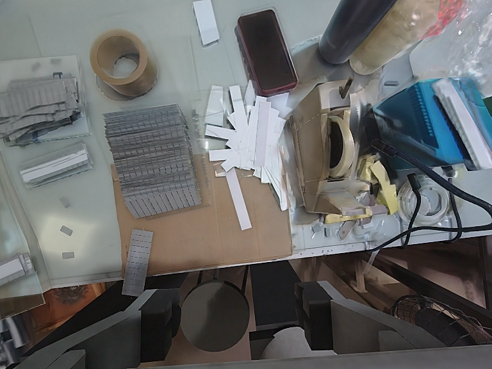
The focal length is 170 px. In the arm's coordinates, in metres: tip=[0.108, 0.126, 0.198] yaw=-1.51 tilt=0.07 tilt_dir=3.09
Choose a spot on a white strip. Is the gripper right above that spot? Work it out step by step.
White strip: at (467, 136)
Where the gripper would land: (240, 213)
Offset right in the image ≈ 0.350 m
Offset up in the image ≈ 0.119 m
Image right, in the arm's axes = (cos(yaw), sin(yaw)) = (cos(-1.51), sin(-1.51)) = (0.061, -0.998)
Image up, in the arm's axes = (-sin(yaw), cos(yaw)) = (0.998, 0.061)
Move = offset right × image right + offset up × image up = 0.350 × (0.061, -0.998) + 0.119 × (0.998, 0.061) = (0.140, -0.342) m
Goal = tip + move = (0.108, 0.126) + (0.140, -0.342) = (0.248, -0.216) m
Distance to move = √(0.140² + (-0.342)²) = 0.370 m
Lined up (within 0.02 m)? 0.370 ≥ 0.02, so no
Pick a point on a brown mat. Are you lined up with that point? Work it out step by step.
Brown mat: at (200, 236)
Where the gripper would land: (240, 213)
Offset right in the image ≈ -0.080 m
Offset up in the image ≈ -0.044 m
Image right, in the arm's axes = (cos(yaw), sin(yaw)) = (cos(-1.51), sin(-1.51)) = (0.061, -0.998)
Image up, in the arm's axes = (-sin(yaw), cos(yaw)) = (0.998, 0.061)
Move = offset right × image right + offset up × image up = -0.080 × (0.061, -0.998) + (-0.044) × (0.998, 0.061) = (-0.049, 0.077) m
Goal = tip + move = (0.108, 0.126) + (-0.049, 0.077) = (0.059, 0.203) m
Distance to move = √((-0.049)² + 0.077²) = 0.091 m
Lined up (within 0.02 m)? 0.091 ≥ 0.02, so no
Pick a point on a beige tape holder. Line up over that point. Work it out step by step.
Beige tape holder: at (305, 140)
Where the gripper would land: (240, 213)
Offset right in the image ≈ 0.120 m
Offset up in the image ≈ 0.132 m
Image right, in the arm's axes = (cos(yaw), sin(yaw)) = (cos(-1.51), sin(-1.51)) = (0.061, -0.998)
Image up, in the arm's axes = (-sin(yaw), cos(yaw)) = (0.998, 0.061)
Move = offset right × image right + offset up × image up = 0.120 × (0.061, -0.998) + 0.132 × (0.998, 0.061) = (0.139, -0.112) m
Goal = tip + move = (0.108, 0.126) + (0.139, -0.112) = (0.247, 0.014) m
Distance to move = √(0.139² + (-0.112)²) = 0.179 m
Lined up to begin with (within 0.02 m)? 0.179 ≥ 0.02, so no
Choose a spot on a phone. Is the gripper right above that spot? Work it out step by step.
Phone: at (260, 40)
Where the gripper would land: (240, 213)
Offset right in the image ≈ 0.049 m
Offset up in the image ≈ 0.335 m
Image right, in the arm's axes = (cos(yaw), sin(yaw)) = (cos(-1.51), sin(-1.51)) = (0.061, -0.998)
Image up, in the arm's axes = (-sin(yaw), cos(yaw)) = (0.998, 0.061)
Move = offset right × image right + offset up × image up = 0.049 × (0.061, -0.998) + 0.335 × (0.998, 0.061) = (0.337, -0.028) m
Goal = tip + move = (0.108, 0.126) + (0.337, -0.028) = (0.445, 0.098) m
Distance to move = √(0.337² + (-0.028)²) = 0.338 m
Lined up (within 0.02 m)? 0.338 ≥ 0.02, so no
